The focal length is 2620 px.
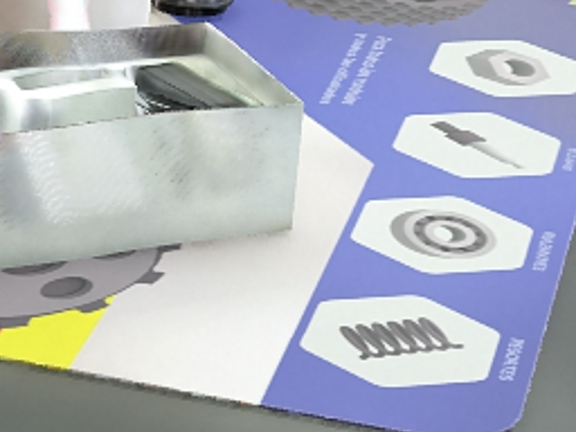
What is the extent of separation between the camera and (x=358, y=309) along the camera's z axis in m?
1.027

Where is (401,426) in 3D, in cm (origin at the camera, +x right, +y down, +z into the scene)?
(4.1, 7.5, 94.4)

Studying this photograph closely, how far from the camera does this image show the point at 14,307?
1.001 m

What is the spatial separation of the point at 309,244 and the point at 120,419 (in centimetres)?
17.1

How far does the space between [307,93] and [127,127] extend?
214 millimetres

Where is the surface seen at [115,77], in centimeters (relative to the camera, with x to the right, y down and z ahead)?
(-7.3, -5.9, 110.6)

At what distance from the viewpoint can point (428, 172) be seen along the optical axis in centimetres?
115.8

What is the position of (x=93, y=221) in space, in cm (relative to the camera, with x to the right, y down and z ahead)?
(-7.7, 0.2, 104.1)

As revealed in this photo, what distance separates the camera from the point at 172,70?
3.646 ft

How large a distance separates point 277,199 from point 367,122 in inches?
5.45

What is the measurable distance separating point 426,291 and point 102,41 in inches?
7.26

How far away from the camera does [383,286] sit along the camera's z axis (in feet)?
3.437

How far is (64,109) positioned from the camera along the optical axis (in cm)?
108.3

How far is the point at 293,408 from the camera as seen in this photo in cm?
94.9

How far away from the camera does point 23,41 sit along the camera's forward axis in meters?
1.102

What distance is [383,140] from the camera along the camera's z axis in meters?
1.186

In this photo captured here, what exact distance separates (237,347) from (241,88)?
0.515 feet
